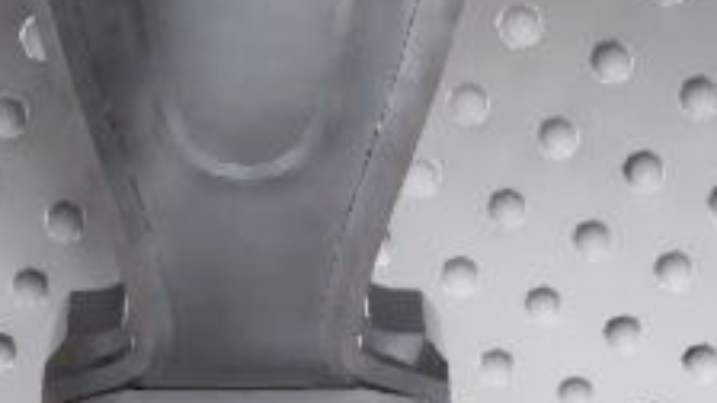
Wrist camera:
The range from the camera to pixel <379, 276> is 165 millimeters.
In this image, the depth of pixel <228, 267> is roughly 99 millimeters.
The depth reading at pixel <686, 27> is 151 millimeters.
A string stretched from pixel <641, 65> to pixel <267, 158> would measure 65 millimeters.
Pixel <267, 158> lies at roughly 94 millimeters from the camera.
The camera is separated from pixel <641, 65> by 153 millimeters.
